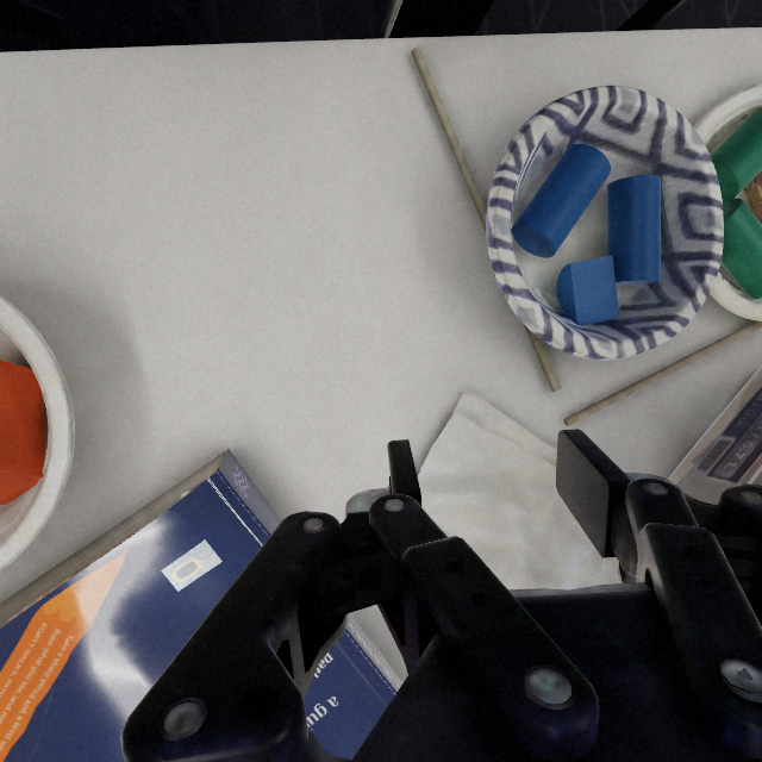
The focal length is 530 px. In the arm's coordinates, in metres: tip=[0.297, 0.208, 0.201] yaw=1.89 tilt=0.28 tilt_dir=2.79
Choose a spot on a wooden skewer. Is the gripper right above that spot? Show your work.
Wooden skewer: pixel (443, 122)
Going straight down, the gripper lands at: (387, 404)
Gap right in the image ≈ 0.042 m
Gap up in the image ≈ 0.163 m
Image right, in the arm's axes = (cos(yaw), sin(yaw)) = (cos(1.89), sin(1.89)) = (-0.314, 0.949)
Image up, in the arm's axes = (-sin(yaw), cos(yaw)) = (-0.949, -0.314)
Move = gap right × image right + gap up × image up = 0.042 × (-0.314, 0.949) + 0.163 × (-0.949, -0.314) = (-0.168, -0.011) m
New position = tip + move = (0.297, 0.208) + (-0.168, -0.011) = (0.129, 0.197) m
Length of the move = √((-0.168)² + (-0.011)²) = 0.168 m
Lined up (within 0.02 m)? 0.168 ≥ 0.02, so no
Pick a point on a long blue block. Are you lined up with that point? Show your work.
Long blue block: pixel (629, 204)
Going straight down, the gripper lands at: (387, 404)
Gap right in the image ≈ 0.146 m
Gap up in the image ≈ 0.109 m
Image right, in the arm's axes = (cos(yaw), sin(yaw)) = (cos(1.89), sin(1.89)) = (-0.314, 0.949)
Image up, in the arm's axes = (-sin(yaw), cos(yaw)) = (-0.949, -0.314)
Move = gap right × image right + gap up × image up = 0.146 × (-0.314, 0.949) + 0.109 × (-0.949, -0.314) = (-0.149, 0.104) m
New position = tip + move = (0.297, 0.208) + (-0.149, 0.104) = (0.148, 0.312) m
Length of the move = √((-0.149)² + 0.104²) = 0.182 m
Lined up (within 0.02 m)? 0.182 ≥ 0.02, so no
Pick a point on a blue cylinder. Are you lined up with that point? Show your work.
Blue cylinder: pixel (578, 180)
Going straight down, the gripper lands at: (387, 404)
Gap right in the image ≈ 0.111 m
Gap up in the image ≈ 0.121 m
Image right, in the arm's axes = (cos(yaw), sin(yaw)) = (cos(1.89), sin(1.89)) = (-0.314, 0.949)
Image up, in the arm's axes = (-sin(yaw), cos(yaw)) = (-0.949, -0.314)
Move = gap right × image right + gap up × image up = 0.111 × (-0.314, 0.949) + 0.121 × (-0.949, -0.314) = (-0.150, 0.067) m
New position = tip + move = (0.297, 0.208) + (-0.150, 0.067) = (0.147, 0.275) m
Length of the move = √((-0.150)² + 0.067²) = 0.164 m
Lined up (within 0.02 m)? 0.164 ≥ 0.02, so no
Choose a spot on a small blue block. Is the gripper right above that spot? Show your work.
Small blue block: pixel (599, 300)
Going straight down, the gripper lands at: (387, 404)
Gap right in the image ≈ 0.130 m
Gap up in the image ≈ 0.054 m
Image right, in the arm's axes = (cos(yaw), sin(yaw)) = (cos(1.89), sin(1.89)) = (-0.314, 0.949)
Image up, in the arm's axes = (-sin(yaw), cos(yaw)) = (-0.949, -0.314)
Move = gap right × image right + gap up × image up = 0.130 × (-0.314, 0.949) + 0.054 × (-0.949, -0.314) = (-0.092, 0.106) m
New position = tip + move = (0.297, 0.208) + (-0.092, 0.106) = (0.205, 0.314) m
Length of the move = √((-0.092)² + 0.106²) = 0.140 m
Lined up (within 0.02 m)? 0.140 ≥ 0.02, so no
